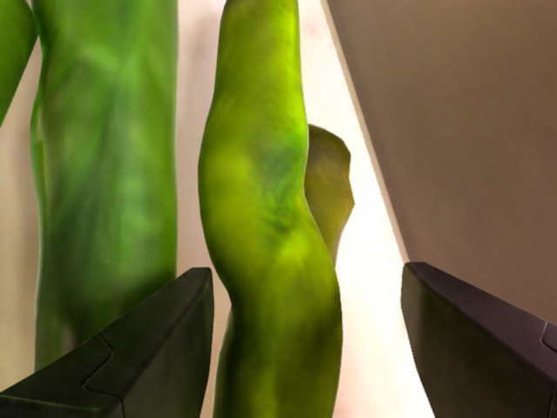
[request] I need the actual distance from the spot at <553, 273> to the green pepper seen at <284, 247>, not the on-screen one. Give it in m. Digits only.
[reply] 0.068
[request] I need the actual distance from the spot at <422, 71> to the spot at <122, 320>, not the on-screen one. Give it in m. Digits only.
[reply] 0.109
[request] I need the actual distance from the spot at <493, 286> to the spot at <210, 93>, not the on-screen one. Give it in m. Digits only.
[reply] 0.094
